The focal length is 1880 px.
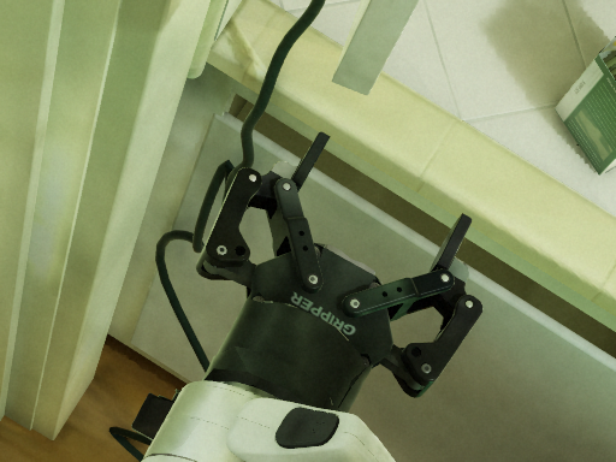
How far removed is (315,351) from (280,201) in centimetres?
9.9

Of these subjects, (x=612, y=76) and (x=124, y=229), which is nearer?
(x=612, y=76)

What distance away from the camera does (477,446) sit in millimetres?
1818

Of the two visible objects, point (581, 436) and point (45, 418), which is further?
point (45, 418)

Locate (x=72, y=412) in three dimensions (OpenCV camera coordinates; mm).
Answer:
(-275, 211, 2199)

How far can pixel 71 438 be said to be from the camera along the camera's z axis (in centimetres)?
218.9

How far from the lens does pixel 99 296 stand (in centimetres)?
171.8

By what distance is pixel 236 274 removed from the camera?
1.000 m

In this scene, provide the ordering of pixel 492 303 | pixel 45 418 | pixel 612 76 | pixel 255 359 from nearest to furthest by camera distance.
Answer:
pixel 255 359 < pixel 612 76 < pixel 492 303 < pixel 45 418

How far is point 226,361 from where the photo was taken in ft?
3.148

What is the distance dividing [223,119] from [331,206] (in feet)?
0.375

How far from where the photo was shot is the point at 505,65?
4.673 feet

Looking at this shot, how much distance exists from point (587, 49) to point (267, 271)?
0.528 m

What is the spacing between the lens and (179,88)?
1398 mm

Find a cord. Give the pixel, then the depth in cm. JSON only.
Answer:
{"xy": [194, 343], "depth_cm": 187.6}

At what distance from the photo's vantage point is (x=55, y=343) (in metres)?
1.836

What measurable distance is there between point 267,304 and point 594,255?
0.471 m

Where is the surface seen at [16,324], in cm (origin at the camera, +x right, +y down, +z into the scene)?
(-28.2, 9.0, 182.3)
